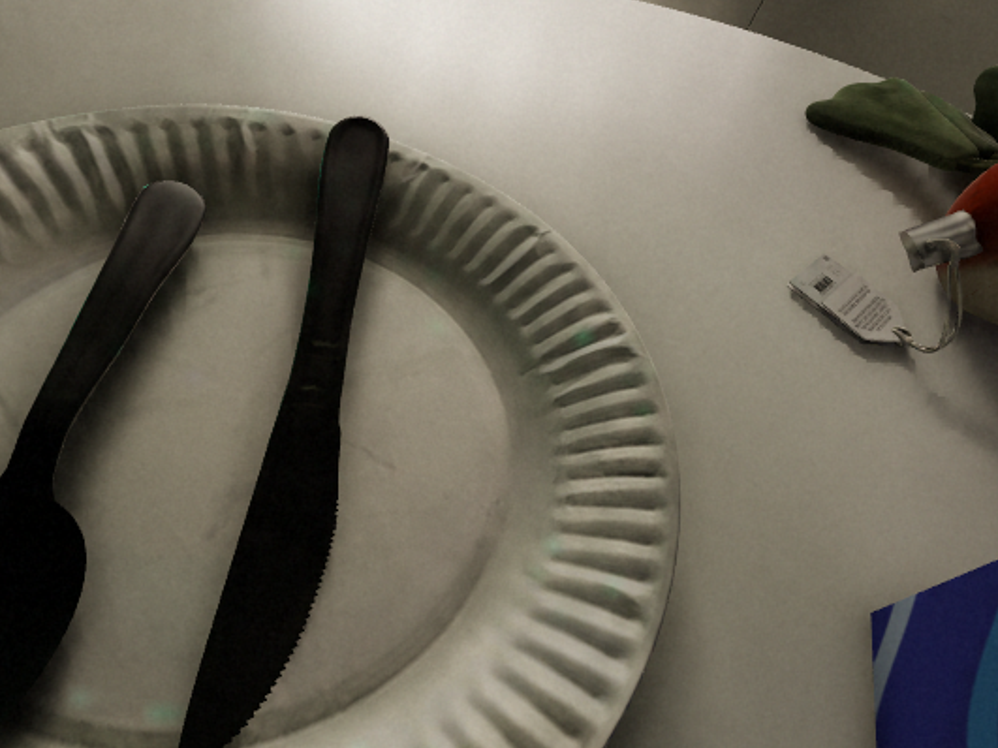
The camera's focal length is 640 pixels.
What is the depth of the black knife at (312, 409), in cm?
17.9
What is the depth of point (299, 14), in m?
0.28
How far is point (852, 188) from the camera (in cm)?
30.4
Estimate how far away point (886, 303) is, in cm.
25.3
